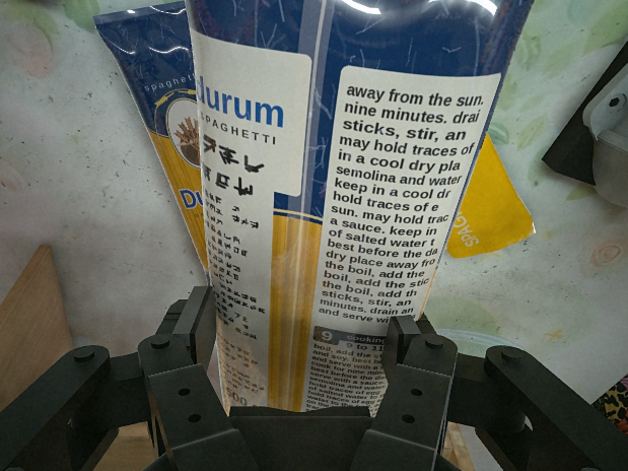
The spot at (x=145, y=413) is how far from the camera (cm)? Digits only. 12.1
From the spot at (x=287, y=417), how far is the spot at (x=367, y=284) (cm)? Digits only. 4.9
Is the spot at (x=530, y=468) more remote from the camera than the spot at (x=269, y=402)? No.
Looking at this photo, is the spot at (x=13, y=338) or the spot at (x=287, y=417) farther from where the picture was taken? spot at (x=13, y=338)
